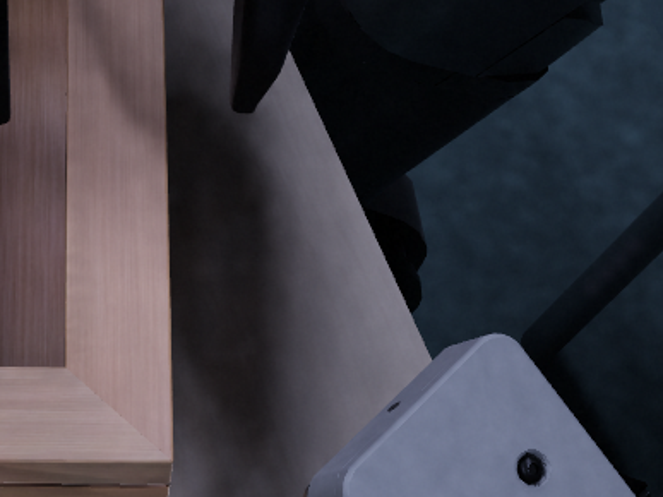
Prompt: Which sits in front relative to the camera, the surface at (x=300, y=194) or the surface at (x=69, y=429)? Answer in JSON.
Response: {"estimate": "surface at (x=69, y=429)"}

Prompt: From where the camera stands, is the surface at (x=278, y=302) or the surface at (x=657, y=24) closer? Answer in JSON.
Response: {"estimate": "surface at (x=278, y=302)"}

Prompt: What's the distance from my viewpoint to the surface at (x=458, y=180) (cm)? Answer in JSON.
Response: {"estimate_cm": 144.9}

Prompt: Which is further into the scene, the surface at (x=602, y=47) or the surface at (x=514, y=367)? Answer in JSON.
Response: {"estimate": "surface at (x=602, y=47)"}

